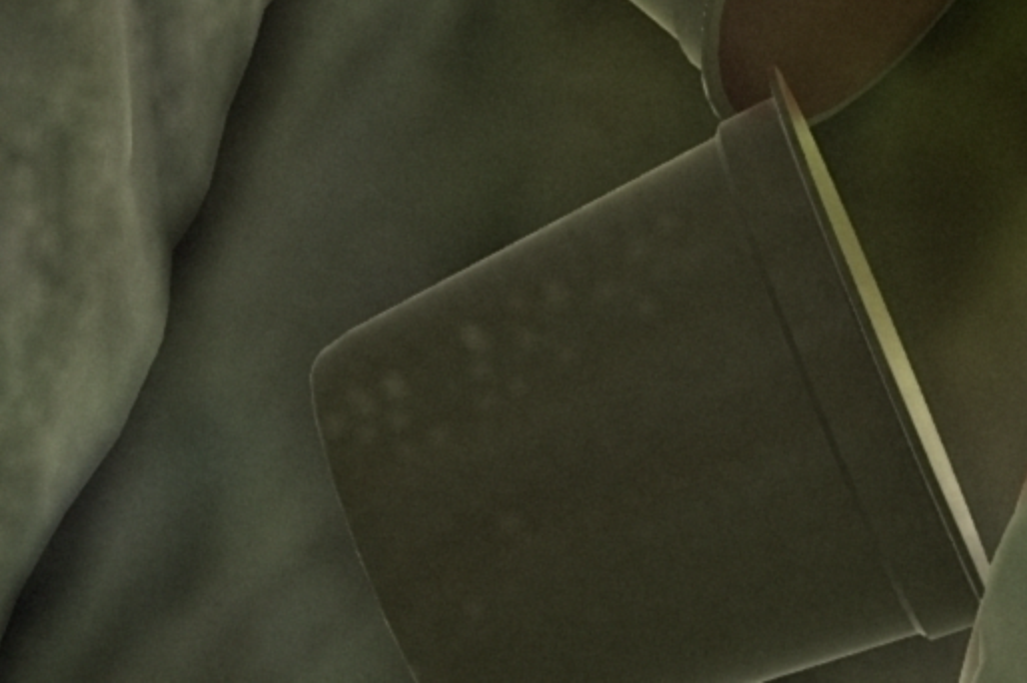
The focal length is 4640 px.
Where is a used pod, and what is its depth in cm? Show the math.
Pixel: (560, 510)
Edge pixels: (359, 557), (897, 335)
Size in pixels = √((897 - 359)² + (557 - 335)²) = 582 px
Real size ≈ 4.5 cm
Depth = focal length × real size / size in pixels = 4640 × 4.5 / 582 = 35.9 cm
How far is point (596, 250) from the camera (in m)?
0.366
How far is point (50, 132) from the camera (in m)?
0.356
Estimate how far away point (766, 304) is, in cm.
35.8
